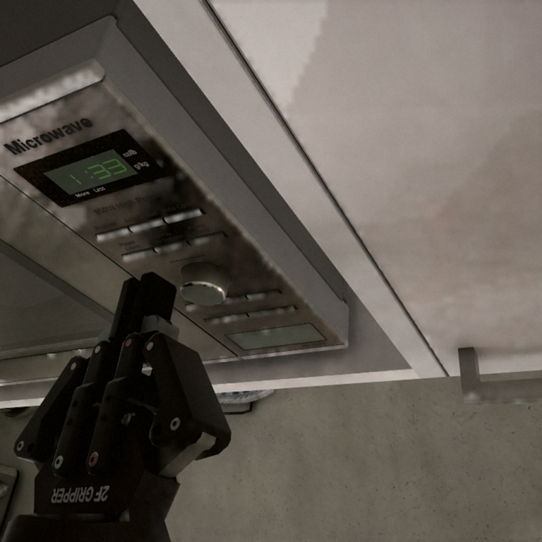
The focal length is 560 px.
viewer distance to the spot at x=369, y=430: 91.6 cm.
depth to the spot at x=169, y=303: 30.6 cm.
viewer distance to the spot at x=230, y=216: 28.0 cm.
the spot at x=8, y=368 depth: 51.4 cm.
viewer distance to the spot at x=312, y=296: 35.7 cm.
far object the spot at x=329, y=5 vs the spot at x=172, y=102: The spot at x=172, y=102.
